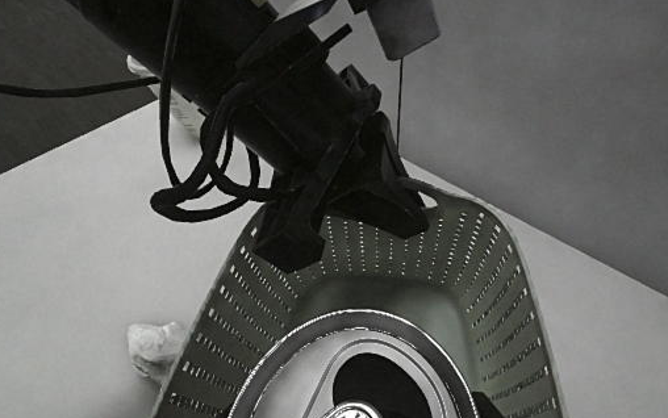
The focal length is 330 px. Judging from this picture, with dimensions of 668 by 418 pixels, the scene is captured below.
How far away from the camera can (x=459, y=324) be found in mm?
234

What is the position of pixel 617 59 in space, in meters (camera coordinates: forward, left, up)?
(0.194, -0.199, 0.104)

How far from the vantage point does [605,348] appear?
271mm

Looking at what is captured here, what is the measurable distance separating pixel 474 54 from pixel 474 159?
4.74 inches

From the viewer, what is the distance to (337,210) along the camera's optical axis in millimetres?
187

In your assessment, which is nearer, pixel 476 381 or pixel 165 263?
pixel 476 381

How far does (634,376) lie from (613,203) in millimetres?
143

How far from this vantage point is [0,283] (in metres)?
0.405

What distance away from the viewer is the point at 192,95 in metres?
0.141

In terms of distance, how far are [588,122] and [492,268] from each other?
15.9 centimetres

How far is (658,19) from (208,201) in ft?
1.479

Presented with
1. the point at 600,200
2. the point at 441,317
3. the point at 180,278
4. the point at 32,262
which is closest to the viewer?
the point at 441,317

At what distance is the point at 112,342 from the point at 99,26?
302mm

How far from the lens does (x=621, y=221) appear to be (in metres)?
0.270

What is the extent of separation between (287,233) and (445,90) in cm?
26.6

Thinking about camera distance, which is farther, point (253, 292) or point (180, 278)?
point (180, 278)

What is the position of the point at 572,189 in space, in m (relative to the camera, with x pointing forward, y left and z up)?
(0.285, -0.229, 0.019)

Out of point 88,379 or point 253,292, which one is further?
point 88,379

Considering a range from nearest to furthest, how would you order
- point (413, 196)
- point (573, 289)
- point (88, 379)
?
point (413, 196), point (573, 289), point (88, 379)

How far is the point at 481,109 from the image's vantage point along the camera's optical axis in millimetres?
299

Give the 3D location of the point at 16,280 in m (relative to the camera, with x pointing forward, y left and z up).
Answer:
(0.404, 0.311, -0.066)

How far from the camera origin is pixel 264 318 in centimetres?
22.8

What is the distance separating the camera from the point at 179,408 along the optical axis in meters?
0.162
